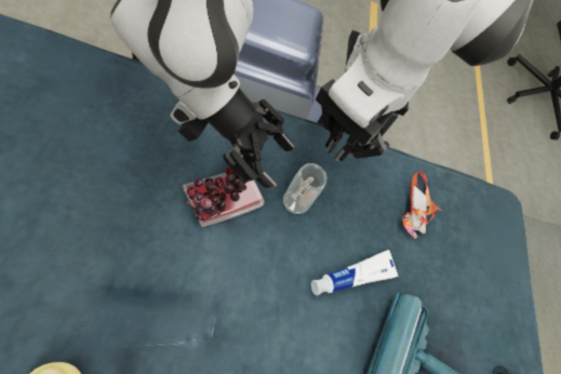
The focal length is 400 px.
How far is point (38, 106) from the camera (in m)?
0.694
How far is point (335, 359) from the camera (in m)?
0.720
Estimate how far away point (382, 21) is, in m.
0.450
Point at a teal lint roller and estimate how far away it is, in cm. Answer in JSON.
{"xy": [409, 368], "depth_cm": 72.8}
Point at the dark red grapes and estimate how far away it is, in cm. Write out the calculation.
Location: (215, 198)
Endpoints: (206, 179), (226, 206)
Size in the image = √((226 - 206)² + (206 - 179)²) = 34 px
Real size ≈ 6.0 cm
Distance from the camera = focal length · real size / size in the image = 400 · 6.0 / 34 = 70.6 cm
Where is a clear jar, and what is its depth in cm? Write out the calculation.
Location: (296, 197)
Endpoints: (292, 180), (317, 197)
Size in the image = √((317 - 292)² + (197 - 180)²) = 30 px
Real size ≈ 5.5 cm
Distance from the camera = focal length · real size / size in the image = 400 · 5.5 / 30 = 73.3 cm
